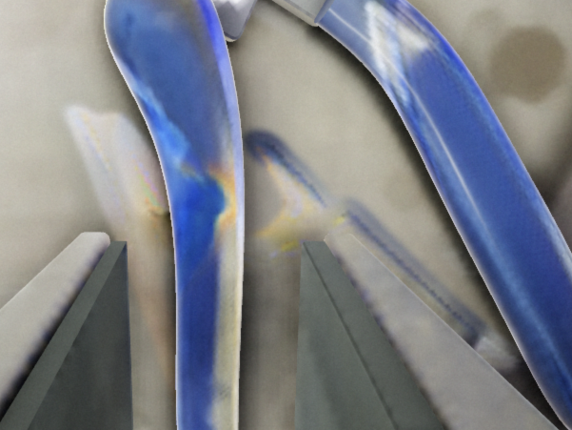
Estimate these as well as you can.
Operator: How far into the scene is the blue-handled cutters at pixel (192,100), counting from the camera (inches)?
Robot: That's 3.7 in.
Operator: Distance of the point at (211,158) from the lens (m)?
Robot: The depth is 0.096 m.
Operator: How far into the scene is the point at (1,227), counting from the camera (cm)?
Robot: Approximately 10.2 cm.
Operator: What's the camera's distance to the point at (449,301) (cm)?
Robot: I'd estimate 12.1 cm.
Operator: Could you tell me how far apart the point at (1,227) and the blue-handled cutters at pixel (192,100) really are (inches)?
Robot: 1.5 in
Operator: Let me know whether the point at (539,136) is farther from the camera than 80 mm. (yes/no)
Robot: yes
